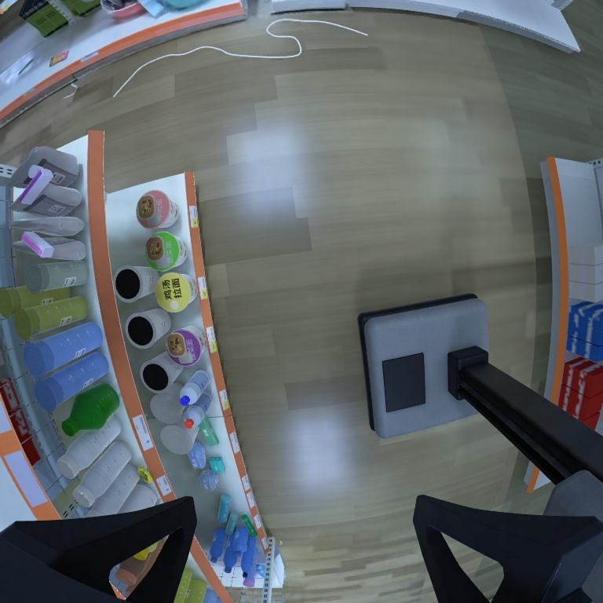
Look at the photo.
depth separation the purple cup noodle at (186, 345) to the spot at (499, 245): 17.3 cm
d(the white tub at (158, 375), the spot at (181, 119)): 98.9 cm
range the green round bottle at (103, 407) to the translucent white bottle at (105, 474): 15.5 cm
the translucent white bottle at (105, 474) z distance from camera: 48.8 cm
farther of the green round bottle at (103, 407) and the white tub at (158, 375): The white tub
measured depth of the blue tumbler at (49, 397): 38.8 cm
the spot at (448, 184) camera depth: 107.9 cm
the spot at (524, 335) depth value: 117.5 cm
